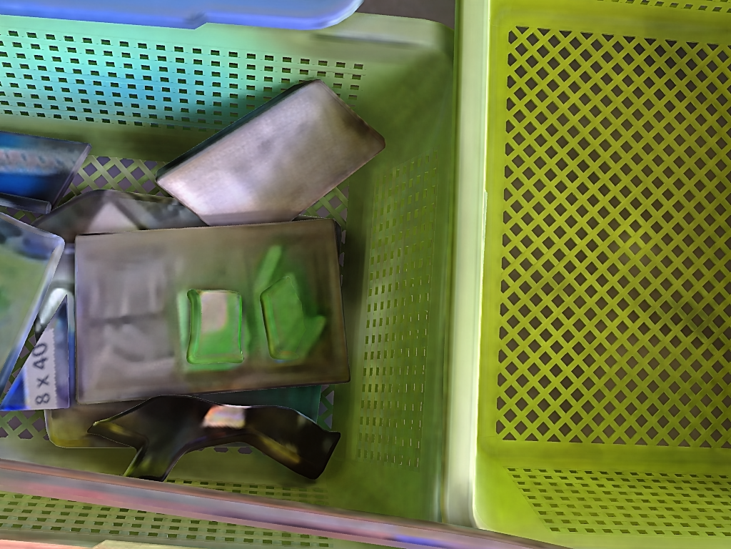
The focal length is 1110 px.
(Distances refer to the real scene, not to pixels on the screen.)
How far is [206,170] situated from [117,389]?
5.25 inches

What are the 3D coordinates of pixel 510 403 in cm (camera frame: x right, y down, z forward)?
(8.7, 7.7, 67.0)

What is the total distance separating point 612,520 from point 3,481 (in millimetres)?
305

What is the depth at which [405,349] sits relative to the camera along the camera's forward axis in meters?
0.591

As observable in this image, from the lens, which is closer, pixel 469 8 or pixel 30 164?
pixel 469 8

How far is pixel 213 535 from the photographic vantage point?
1.808 ft

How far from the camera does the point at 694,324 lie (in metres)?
0.690

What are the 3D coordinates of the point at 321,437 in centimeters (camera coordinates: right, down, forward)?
(-2.5, 9.4, 64.2)

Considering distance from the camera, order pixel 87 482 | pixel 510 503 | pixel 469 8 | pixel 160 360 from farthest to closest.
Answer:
1. pixel 160 360
2. pixel 510 503
3. pixel 469 8
4. pixel 87 482

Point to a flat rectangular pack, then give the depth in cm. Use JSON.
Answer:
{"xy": [150, 330], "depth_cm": 63.4}

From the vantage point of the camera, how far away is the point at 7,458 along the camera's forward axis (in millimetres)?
638

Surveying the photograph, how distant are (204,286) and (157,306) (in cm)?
2.9

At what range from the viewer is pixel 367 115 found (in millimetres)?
630

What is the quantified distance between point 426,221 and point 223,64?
13.5 cm

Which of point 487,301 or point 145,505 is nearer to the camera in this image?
point 145,505

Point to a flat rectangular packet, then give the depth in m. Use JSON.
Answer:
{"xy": [287, 159], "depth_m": 0.624}

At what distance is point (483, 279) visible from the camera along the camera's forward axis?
671 millimetres

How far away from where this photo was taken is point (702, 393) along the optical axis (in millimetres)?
687

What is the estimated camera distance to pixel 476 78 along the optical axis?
553mm
